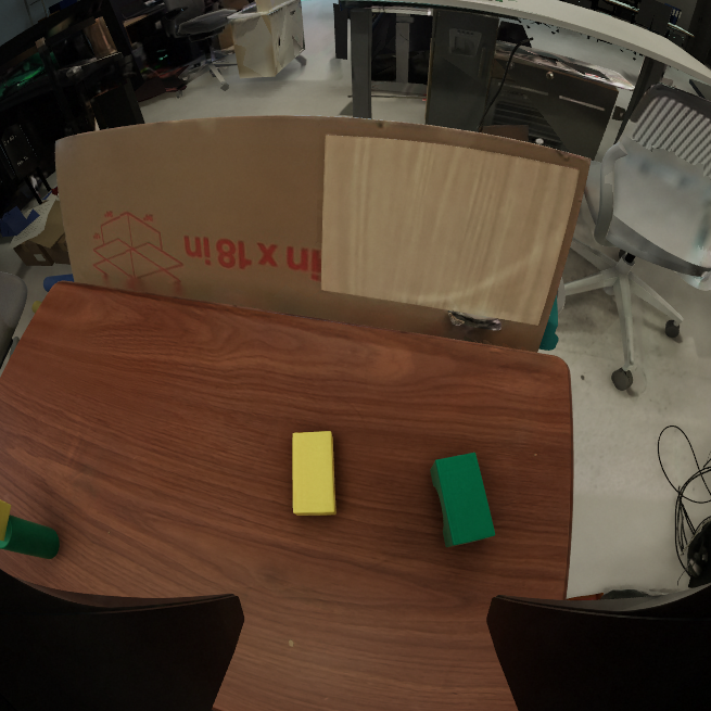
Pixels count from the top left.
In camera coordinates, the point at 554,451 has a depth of 11.2 inches.
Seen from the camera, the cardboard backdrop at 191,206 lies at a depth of 14.5 inches.
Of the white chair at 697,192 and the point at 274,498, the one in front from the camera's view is the point at 274,498.
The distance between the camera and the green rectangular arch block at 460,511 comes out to 9.4 inches.
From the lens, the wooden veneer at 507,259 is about 12.8 inches away.
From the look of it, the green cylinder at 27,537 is 8.4 inches from the camera.
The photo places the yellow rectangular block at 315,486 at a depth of 10.4 inches.
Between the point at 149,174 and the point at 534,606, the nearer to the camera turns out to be the point at 534,606.
